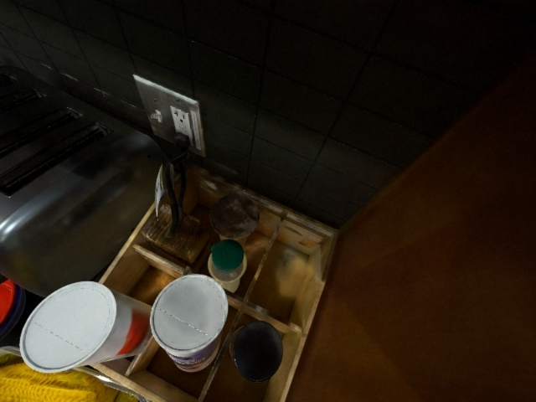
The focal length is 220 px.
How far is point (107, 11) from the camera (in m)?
0.266
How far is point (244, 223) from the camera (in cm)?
36.8
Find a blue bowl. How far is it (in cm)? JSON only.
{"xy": [13, 321], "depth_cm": 32.4}
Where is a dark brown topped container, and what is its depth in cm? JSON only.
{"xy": [224, 215], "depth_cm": 37.0}
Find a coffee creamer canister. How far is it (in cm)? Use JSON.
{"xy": [200, 301], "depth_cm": 23.6}
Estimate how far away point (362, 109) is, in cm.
23.2
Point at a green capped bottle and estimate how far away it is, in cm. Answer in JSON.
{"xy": [231, 270], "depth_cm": 26.9}
